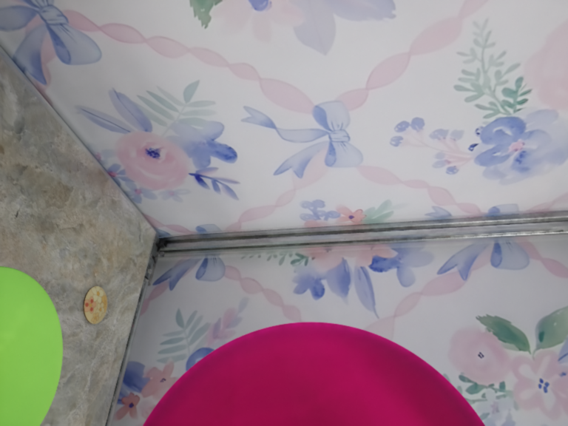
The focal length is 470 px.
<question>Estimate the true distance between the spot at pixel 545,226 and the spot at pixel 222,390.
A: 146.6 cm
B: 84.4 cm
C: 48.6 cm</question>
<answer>B: 84.4 cm</answer>
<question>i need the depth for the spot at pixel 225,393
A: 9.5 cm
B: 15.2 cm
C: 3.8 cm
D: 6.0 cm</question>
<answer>A: 9.5 cm</answer>
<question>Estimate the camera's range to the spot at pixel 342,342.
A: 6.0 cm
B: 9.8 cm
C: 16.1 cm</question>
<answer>B: 9.8 cm</answer>
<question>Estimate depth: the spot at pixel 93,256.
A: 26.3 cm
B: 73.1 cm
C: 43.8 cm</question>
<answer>B: 73.1 cm</answer>
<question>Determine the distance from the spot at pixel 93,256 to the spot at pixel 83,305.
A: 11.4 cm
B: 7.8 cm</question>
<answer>B: 7.8 cm</answer>
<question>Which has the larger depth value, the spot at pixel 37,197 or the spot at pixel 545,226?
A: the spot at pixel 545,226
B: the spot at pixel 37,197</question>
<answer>A: the spot at pixel 545,226</answer>
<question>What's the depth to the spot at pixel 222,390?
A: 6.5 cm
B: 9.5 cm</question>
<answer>B: 9.5 cm</answer>
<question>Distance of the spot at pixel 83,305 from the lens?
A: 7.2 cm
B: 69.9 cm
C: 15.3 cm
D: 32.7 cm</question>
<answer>B: 69.9 cm</answer>
